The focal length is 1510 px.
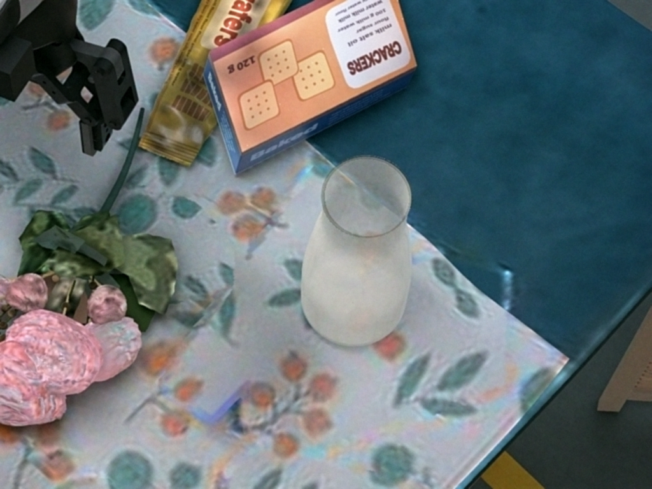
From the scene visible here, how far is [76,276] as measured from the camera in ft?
3.669

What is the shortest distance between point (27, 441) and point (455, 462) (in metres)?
0.318

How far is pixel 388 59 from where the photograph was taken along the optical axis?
1.207 m

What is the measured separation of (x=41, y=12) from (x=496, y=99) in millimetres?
482

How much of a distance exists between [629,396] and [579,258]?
2.415 feet

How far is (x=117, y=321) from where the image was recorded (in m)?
1.106

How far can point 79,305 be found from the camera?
1.154 meters

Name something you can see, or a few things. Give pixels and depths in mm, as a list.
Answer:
- translucent glass container [378, 198]: 1072 mm
- pink flower bouquet [51, 342]: 1057 mm

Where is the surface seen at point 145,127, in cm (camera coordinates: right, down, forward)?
(-14.7, -9.5, 122.7)

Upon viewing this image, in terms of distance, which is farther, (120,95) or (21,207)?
(21,207)

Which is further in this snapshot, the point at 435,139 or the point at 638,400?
the point at 638,400

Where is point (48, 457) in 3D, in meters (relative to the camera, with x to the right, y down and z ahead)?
(-0.205, 0.158, 1.119)

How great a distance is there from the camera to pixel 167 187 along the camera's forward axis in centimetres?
120.7

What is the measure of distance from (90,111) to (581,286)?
1.419 feet

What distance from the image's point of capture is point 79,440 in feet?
3.688

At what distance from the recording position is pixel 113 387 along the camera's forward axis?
3.742 feet

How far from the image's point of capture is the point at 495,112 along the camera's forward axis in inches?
48.80

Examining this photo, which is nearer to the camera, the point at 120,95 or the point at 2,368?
the point at 120,95
